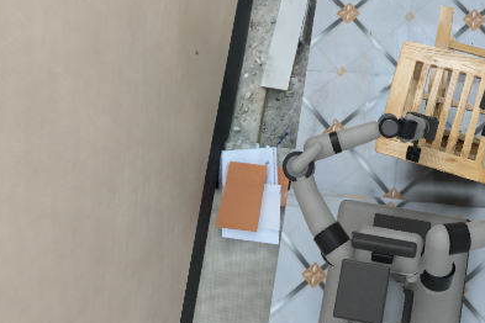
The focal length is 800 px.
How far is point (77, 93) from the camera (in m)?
1.951
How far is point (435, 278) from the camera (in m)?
2.268
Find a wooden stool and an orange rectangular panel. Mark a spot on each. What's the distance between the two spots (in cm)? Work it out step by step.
Wooden stool: pixel (417, 62), depth ≈ 259.6 cm
Orange rectangular panel: pixel (244, 190), depth ≈ 308.5 cm
Offset in the image plane ≈ 78.6 cm
Depth offset = 308.5 - 259.6 = 48.9 cm
Total distance = sqrt(offset in the image plane^2 + depth offset^2) = sqrt(78.6^2 + 48.9^2) = 92.6 cm
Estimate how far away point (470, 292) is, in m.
2.893
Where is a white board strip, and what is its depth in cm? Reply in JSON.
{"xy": [285, 54], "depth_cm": 337.9}
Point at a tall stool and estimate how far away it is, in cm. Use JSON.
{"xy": [442, 40], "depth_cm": 288.4}
